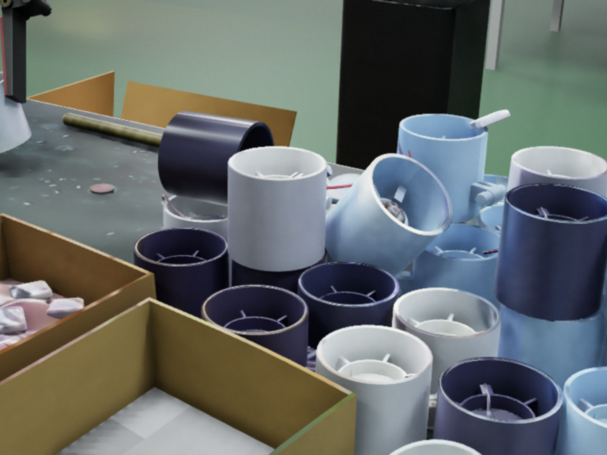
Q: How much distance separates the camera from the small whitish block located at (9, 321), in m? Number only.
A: 0.551
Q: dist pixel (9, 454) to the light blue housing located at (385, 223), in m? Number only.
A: 0.230
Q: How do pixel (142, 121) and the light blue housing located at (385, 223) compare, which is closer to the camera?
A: light blue housing located at (385, 223)
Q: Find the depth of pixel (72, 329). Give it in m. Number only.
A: 0.517
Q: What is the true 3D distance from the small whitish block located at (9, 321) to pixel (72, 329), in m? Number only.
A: 0.054
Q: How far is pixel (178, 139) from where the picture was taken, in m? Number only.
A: 0.635
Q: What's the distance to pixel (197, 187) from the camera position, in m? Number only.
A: 0.636
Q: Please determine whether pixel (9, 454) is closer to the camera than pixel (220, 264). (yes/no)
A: Yes.
